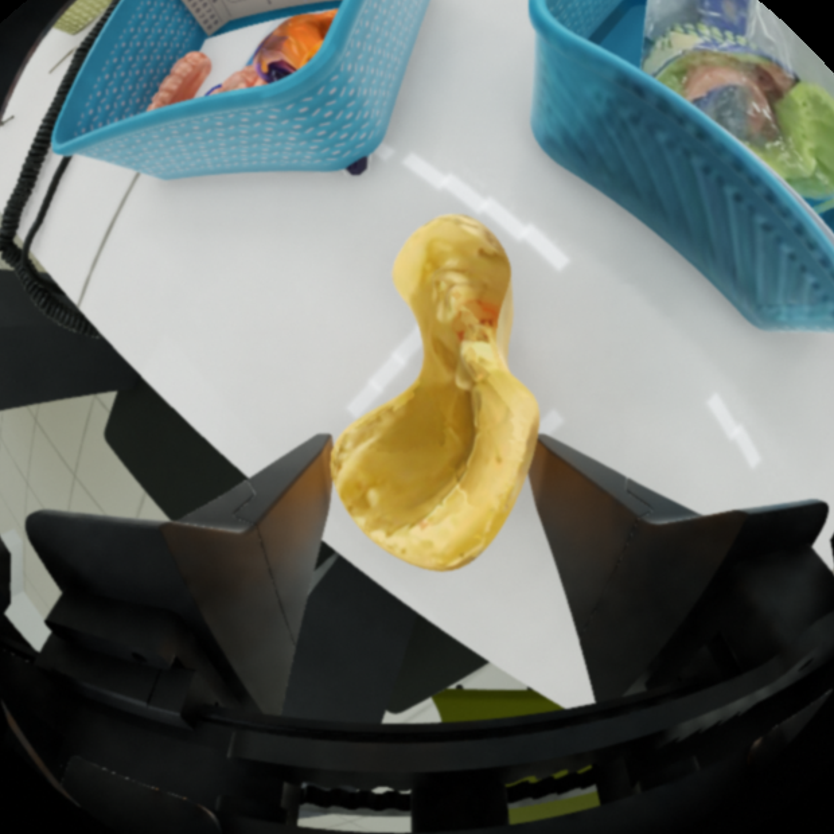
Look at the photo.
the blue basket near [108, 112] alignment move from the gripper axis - 14.8 cm to the left; 14.4 cm up.
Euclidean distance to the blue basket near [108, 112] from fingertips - 22.0 cm.
